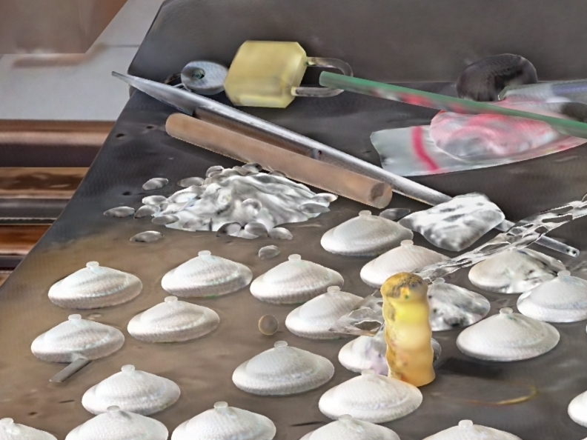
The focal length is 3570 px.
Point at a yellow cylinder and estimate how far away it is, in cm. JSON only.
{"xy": [407, 327], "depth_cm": 98.9}
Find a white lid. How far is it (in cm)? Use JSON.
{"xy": [279, 375], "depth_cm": 99.9}
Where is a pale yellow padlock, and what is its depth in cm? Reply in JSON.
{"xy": [257, 78], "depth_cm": 120.2}
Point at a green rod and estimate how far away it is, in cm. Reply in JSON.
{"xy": [442, 100], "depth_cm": 116.9}
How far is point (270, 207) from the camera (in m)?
1.118
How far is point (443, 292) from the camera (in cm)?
103.8
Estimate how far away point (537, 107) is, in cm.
116.6
